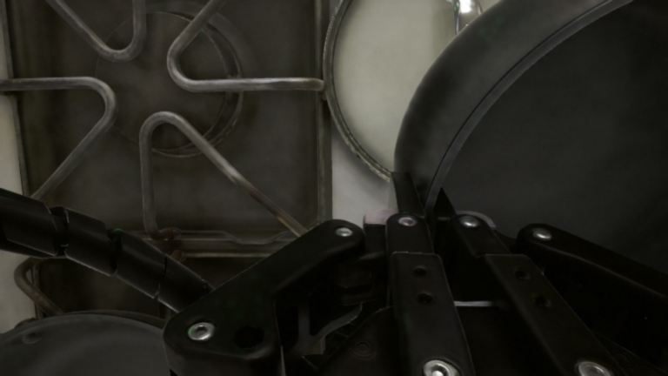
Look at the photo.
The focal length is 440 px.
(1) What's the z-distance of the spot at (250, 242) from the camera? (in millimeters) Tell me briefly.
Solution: 307 millimeters from the camera.
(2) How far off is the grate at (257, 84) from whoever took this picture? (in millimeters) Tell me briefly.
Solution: Close to 261 millimeters.
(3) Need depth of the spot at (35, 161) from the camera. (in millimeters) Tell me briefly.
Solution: Somewhere near 315 millimeters.
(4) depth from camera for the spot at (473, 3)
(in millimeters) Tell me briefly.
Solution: Approximately 237 millimeters.
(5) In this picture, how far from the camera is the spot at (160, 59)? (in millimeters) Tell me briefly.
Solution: 284 millimeters or so.
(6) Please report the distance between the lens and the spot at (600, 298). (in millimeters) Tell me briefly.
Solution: Roughly 115 millimeters.
